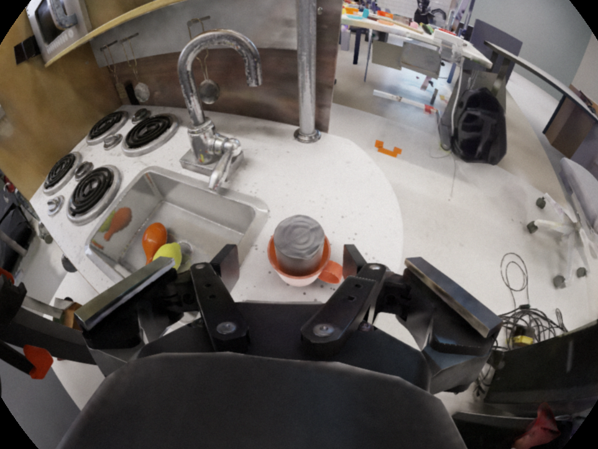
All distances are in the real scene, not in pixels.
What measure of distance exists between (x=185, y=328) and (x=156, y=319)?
0.118ft

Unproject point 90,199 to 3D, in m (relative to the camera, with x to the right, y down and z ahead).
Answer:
(-0.341, -0.039, 0.286)

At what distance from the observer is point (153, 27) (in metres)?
0.266

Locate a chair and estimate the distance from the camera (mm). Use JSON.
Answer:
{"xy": [569, 235], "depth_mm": 739}

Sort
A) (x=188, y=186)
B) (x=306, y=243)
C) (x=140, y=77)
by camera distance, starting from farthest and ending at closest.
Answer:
(x=140, y=77) → (x=188, y=186) → (x=306, y=243)

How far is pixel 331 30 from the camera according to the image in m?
0.238

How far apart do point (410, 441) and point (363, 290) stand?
0.206 feet

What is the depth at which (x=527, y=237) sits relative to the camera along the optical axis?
894 mm

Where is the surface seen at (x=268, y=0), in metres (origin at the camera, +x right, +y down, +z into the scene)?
(-0.038, -0.278, 0.204)

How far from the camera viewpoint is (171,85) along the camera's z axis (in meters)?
0.406

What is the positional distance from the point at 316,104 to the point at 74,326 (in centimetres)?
104.9

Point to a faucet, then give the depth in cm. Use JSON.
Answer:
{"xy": [184, 63], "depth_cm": 20.0}

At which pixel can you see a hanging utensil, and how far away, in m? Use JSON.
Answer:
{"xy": [213, 92], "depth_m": 0.325}

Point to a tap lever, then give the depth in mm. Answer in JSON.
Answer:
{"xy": [227, 149], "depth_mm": 288}

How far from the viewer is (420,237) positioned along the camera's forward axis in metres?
0.913

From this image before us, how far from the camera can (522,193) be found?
1076 millimetres

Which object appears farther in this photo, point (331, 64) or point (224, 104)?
point (224, 104)

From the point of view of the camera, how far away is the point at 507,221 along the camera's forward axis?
0.953m

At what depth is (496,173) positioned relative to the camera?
1161 millimetres

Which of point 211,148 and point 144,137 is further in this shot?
point 144,137

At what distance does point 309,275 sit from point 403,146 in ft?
4.240
